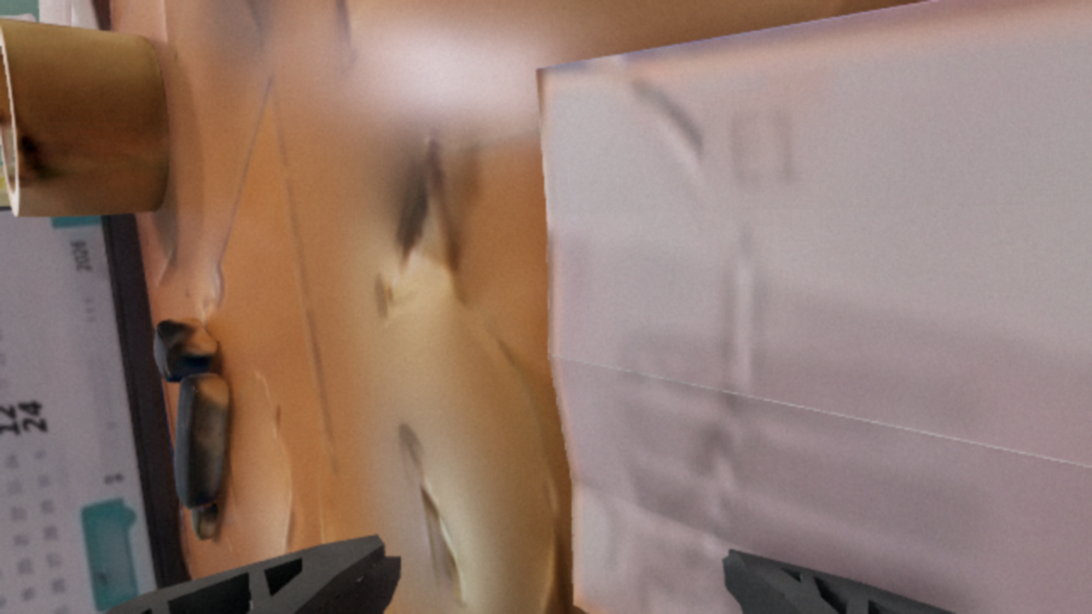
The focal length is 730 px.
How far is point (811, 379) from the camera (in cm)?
9.8
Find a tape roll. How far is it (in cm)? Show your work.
Location: (74, 96)
Endpoints: (84, 27), (84, 216)
Span in pixels = 216 - 27 = 189 px
True span: about 9.4 cm
Distance = focal length * true span / span in pixels = 730 * 9.4 / 189 = 36.3 cm
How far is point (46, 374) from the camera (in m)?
0.41
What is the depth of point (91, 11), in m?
0.45
